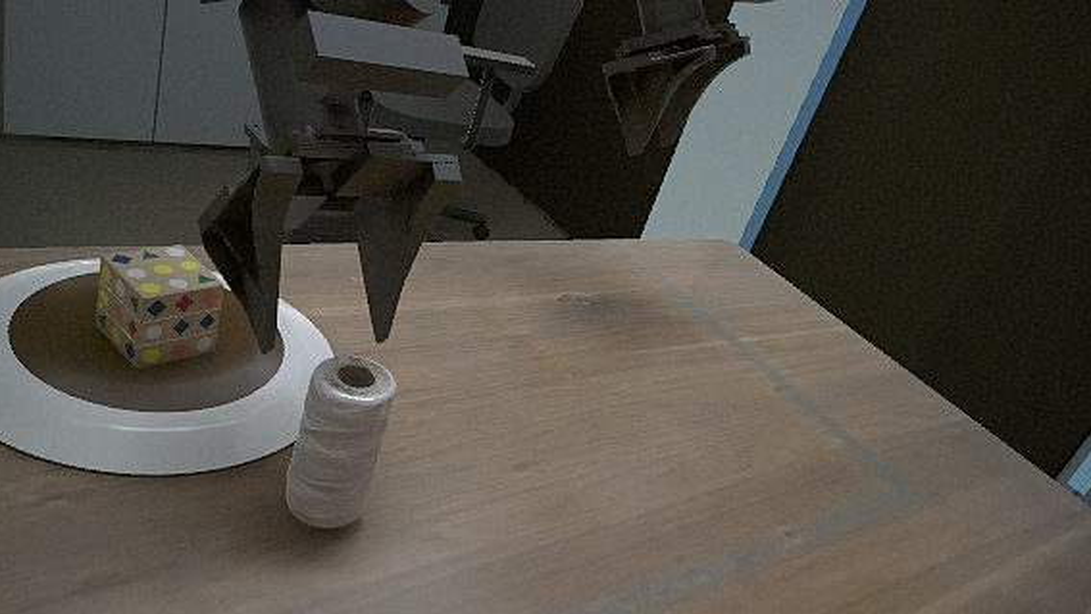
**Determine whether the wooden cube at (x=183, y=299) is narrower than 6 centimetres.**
No

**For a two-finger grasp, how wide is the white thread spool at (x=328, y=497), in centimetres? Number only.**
4.9

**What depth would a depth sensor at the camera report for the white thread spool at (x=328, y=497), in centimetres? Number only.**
53.7

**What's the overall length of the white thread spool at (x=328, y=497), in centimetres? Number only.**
10.8

